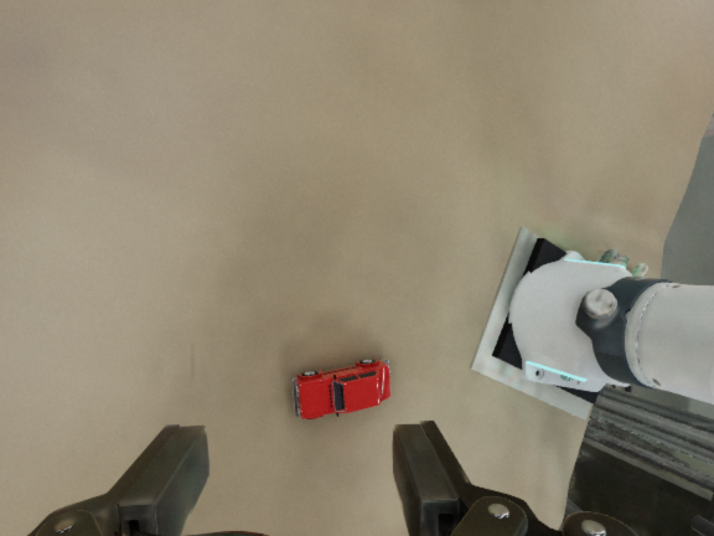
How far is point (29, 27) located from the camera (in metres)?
0.33

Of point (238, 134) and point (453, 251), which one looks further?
point (453, 251)

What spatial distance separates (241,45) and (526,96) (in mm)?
372

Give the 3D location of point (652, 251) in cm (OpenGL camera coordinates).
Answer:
(46.5, 2.7, -70.0)

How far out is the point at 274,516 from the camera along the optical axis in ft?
1.49

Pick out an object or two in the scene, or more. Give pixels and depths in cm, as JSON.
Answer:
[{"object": "red toy car", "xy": [319, 391], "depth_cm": 43.6}]

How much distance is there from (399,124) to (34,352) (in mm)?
431

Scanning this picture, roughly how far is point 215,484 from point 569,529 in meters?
0.41

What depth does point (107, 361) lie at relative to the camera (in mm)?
372

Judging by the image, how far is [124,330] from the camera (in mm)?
377

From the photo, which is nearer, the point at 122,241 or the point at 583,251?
the point at 122,241

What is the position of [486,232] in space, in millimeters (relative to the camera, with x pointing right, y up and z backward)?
(164, 46, -554)

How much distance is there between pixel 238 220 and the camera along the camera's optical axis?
0.42m

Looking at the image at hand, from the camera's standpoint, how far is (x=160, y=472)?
0.391ft

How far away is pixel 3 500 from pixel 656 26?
1000mm

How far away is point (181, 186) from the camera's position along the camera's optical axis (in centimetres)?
39.1

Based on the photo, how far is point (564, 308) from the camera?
509mm

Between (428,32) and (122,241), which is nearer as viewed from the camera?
(122,241)
